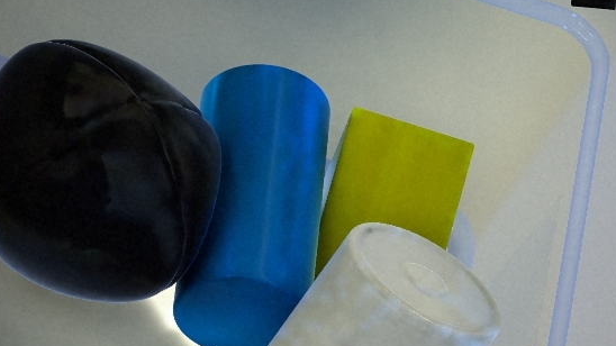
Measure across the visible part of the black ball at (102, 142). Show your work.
Actual span: about 5.2 cm
Opposite edges: (45, 287), (135, 61)
Span in pixels = sqrt((135 - 45)^2 + (287 - 61)^2) = 243 px
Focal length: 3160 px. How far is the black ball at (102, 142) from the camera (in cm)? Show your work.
Distance = focal length * actual span / span in pixels = 3160 * 5.2 / 243 = 67.6 cm
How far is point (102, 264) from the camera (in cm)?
66.9
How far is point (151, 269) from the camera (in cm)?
67.1
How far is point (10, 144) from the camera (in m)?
0.66
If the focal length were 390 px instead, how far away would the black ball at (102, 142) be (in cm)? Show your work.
Distance = focal length * actual span / span in pixels = 390 * 5.2 / 243 = 8.3 cm
